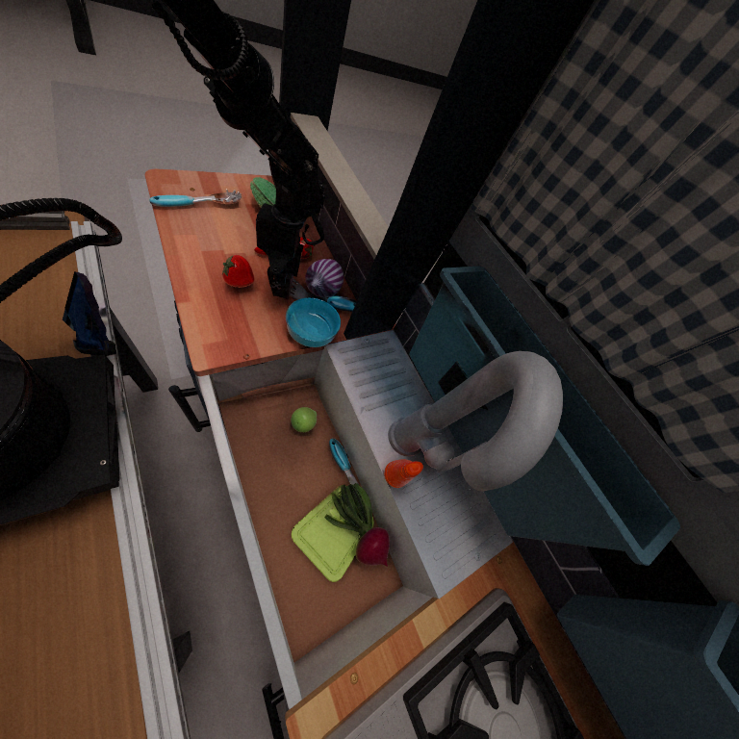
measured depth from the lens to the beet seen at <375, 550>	34.8 cm
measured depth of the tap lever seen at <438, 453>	31.3 cm
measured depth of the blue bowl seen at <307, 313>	42.4 cm
